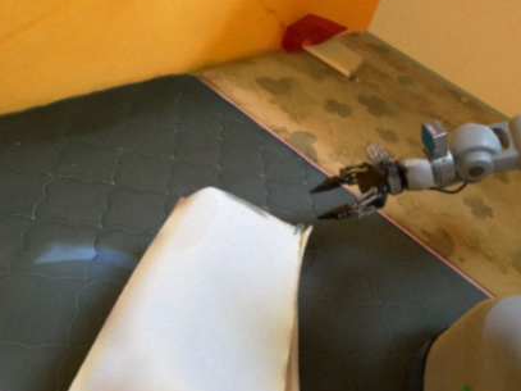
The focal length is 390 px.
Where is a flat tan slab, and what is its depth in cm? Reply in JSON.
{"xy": [342, 60], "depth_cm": 162.4}
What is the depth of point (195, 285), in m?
0.459
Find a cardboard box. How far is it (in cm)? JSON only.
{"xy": [200, 322], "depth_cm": 43.1}
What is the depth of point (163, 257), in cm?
47.8
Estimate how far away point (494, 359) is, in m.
0.536
